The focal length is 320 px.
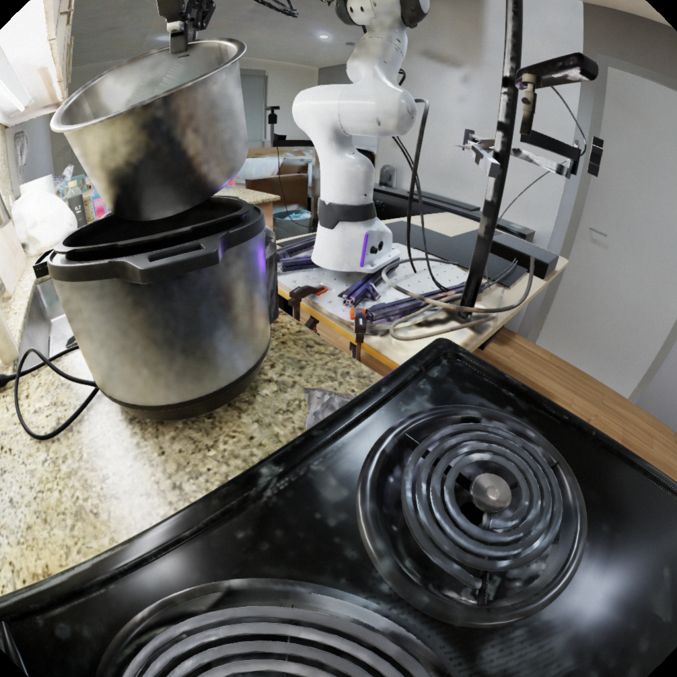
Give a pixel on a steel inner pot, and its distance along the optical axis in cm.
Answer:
(140, 162), 19.8 cm

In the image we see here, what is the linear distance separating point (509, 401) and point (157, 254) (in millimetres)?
346

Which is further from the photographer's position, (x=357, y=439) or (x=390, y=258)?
(x=390, y=258)

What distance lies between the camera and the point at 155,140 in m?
0.186

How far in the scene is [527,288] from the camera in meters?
0.524

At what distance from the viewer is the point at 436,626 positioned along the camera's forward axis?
128 millimetres

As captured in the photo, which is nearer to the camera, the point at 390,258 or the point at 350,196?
the point at 350,196

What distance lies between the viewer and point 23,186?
691mm

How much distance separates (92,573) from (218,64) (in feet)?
1.566

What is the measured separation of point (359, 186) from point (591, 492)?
1.952ft

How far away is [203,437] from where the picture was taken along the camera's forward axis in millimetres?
300

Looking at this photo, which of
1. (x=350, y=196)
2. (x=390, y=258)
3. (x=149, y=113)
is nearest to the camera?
(x=149, y=113)

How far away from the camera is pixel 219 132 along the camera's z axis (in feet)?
0.743

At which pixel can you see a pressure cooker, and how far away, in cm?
(177,352), 24.4 cm

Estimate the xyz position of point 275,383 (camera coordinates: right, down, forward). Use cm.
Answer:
(-7.7, 5.4, 37.6)

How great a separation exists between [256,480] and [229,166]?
28.5 cm

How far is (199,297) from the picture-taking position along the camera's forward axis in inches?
9.22

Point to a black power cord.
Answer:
(0, 377)

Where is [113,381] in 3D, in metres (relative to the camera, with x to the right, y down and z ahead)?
(-0.214, 0.041, 0.245)

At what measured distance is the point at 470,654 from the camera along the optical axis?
0.357ft
